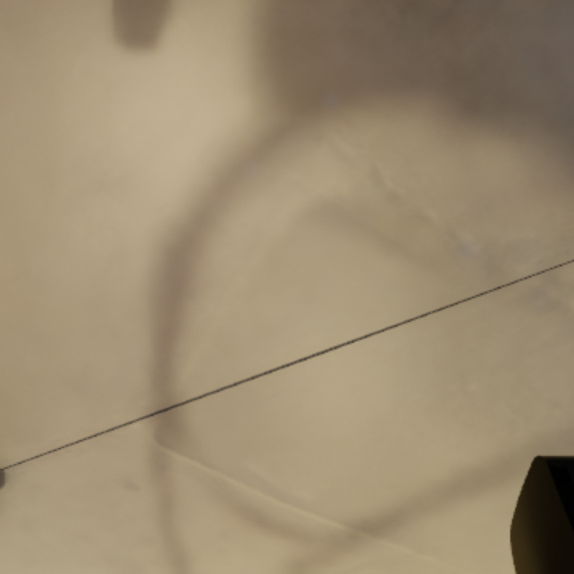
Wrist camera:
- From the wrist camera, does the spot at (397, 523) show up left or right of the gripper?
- right
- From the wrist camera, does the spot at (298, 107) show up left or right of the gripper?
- right
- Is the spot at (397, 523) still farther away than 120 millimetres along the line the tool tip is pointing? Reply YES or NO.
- NO
